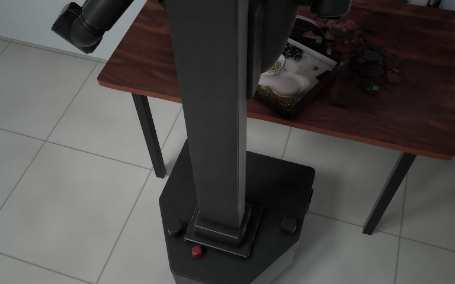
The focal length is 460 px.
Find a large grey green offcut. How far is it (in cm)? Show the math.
Location: (374, 58)
Edge pixels: (363, 55), (380, 55)
Apparent span = 380 - 363 = 17 px
Physical span ≈ 6.3 cm
Distance = focal length × physical span / apparent span = 460 × 6.3 / 17 = 170.5 cm
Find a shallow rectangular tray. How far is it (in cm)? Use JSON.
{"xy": [296, 81], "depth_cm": 157.9}
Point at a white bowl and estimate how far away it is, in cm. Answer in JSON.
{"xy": [268, 72], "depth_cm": 156.4}
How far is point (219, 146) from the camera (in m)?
1.241
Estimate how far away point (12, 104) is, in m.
2.535
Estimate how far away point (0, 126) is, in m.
2.447
